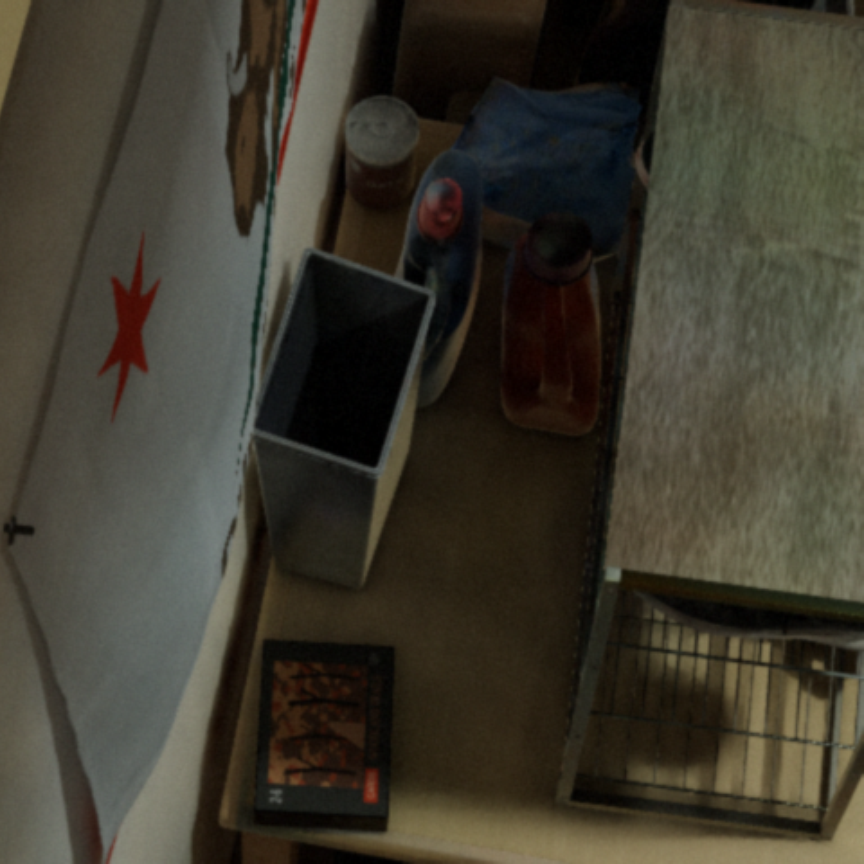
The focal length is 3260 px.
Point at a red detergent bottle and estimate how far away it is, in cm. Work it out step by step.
Pixel: (551, 348)
Opposite edges: (502, 332), (599, 334)
Span in pixels = √((599 - 502)² + (334 - 332)²) = 97 px
True span ≈ 11.0 cm
Depth = focal length · true span / span in pixels = 3260 · 11.0 / 97 = 369.7 cm
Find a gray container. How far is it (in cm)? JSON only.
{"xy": [333, 312], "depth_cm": 346.5}
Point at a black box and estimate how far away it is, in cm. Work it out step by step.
Pixel: (324, 740)
Opposite edges: (320, 827), (330, 643)
Span in pixels = √((330 - 320)² + (827 - 643)²) = 184 px
True span ≈ 20.1 cm
Depth = focal length · true span / span in pixels = 3260 · 20.1 / 184 = 356.1 cm
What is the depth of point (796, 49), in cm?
316.2
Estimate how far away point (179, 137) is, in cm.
226.8
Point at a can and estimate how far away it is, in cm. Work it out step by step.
Pixel: (371, 189)
Opposite edges: (345, 174), (413, 179)
Span in pixels = √((413 - 345)² + (179 - 174)²) = 68 px
True span ≈ 7.9 cm
Depth = focal length · true span / span in pixels = 3260 · 7.9 / 68 = 378.7 cm
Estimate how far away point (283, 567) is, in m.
3.612
